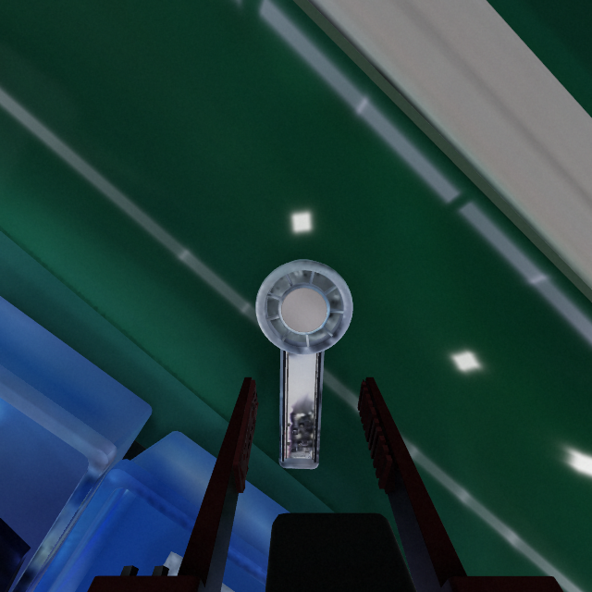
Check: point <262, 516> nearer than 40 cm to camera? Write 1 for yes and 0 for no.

1

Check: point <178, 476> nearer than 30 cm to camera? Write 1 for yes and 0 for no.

1

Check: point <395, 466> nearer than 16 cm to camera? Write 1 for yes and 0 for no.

1

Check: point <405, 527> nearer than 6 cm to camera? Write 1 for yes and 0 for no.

0

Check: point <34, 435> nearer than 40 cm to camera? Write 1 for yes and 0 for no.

1

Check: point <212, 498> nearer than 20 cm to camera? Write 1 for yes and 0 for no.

1

